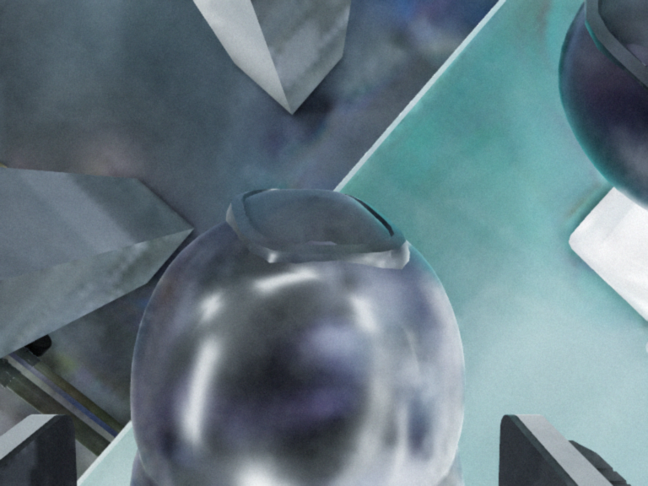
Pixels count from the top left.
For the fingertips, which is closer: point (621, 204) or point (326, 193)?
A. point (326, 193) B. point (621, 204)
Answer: A
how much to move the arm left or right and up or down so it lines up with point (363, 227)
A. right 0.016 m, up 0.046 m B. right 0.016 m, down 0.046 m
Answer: A
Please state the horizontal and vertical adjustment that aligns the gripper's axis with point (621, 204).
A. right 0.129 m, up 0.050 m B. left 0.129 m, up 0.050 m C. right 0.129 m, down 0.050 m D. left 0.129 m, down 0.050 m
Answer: A
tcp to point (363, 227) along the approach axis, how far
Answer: 0.008 m
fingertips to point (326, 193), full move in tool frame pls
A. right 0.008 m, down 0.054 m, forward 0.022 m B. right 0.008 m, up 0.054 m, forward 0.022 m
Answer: B
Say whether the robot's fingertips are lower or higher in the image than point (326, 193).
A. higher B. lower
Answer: B
